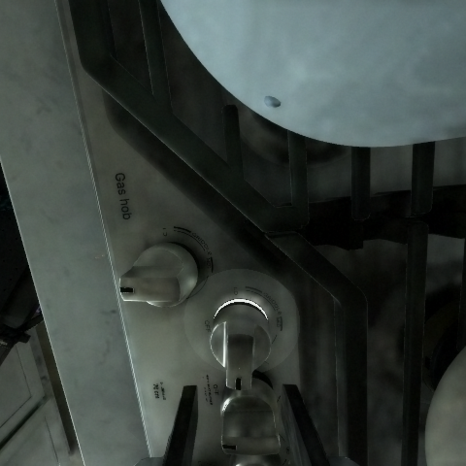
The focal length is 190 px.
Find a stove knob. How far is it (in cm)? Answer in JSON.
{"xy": [232, 327], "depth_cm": 12.0}
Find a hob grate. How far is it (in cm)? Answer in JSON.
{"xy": [357, 319], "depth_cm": 12.0}
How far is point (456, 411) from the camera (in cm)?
9.9
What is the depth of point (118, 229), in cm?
15.1
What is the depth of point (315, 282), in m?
0.184
